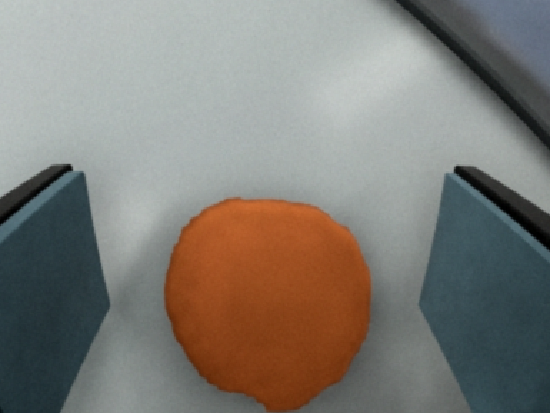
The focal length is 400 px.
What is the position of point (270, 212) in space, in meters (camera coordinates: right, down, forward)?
(-0.001, 0.001, 0.084)

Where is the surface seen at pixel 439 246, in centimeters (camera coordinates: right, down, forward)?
(3.0, 0.7, 6.7)

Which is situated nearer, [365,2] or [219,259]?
[219,259]

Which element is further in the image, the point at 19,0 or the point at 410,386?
the point at 19,0

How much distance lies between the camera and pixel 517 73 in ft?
0.308

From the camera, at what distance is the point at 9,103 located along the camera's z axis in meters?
0.095

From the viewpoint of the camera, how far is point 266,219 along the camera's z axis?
84 mm

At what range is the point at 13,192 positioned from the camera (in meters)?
0.051

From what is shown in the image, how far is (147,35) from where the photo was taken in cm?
10.1

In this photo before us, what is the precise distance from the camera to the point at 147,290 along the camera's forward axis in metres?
0.083

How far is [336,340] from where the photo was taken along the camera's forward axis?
7.7cm

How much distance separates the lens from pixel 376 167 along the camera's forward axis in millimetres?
92

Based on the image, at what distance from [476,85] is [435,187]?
36 millimetres

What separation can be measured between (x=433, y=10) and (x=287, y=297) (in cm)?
8.7
